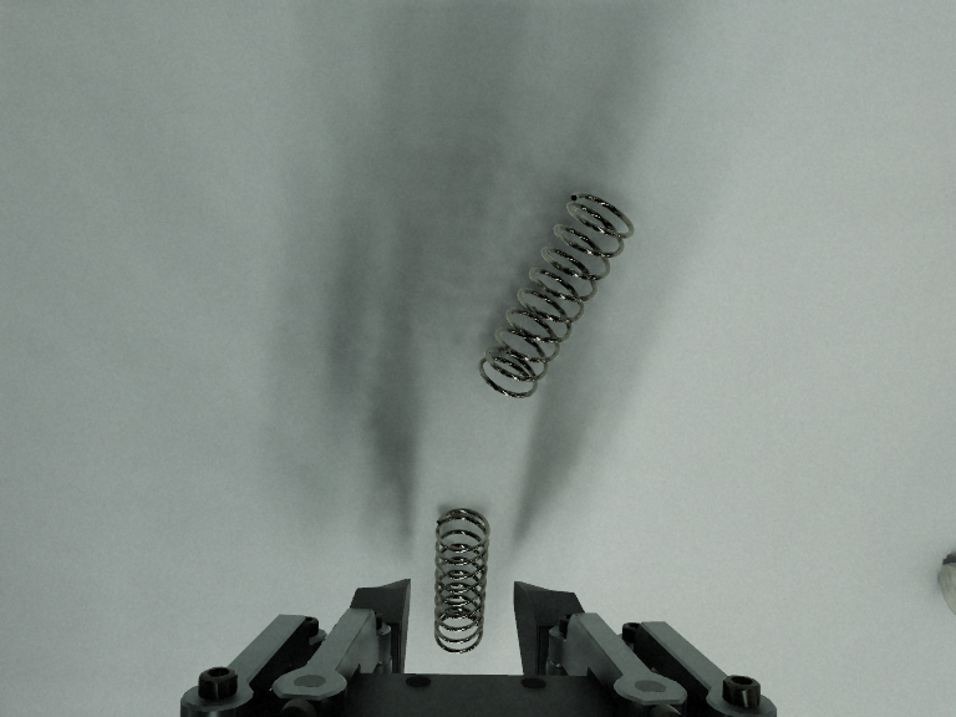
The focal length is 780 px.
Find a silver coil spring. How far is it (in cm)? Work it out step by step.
Pixel: (471, 613)
Endpoints: (435, 579), (486, 582)
Span in the image = √((486 - 435)² + (582 - 579)²) = 51 px
Physical span ≈ 1.6 cm
Depth = focal length × physical span / span in the image = 780 × 1.6 / 51 = 24.5 cm
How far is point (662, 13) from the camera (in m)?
0.155
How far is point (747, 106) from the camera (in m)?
0.166
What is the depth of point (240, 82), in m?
0.161
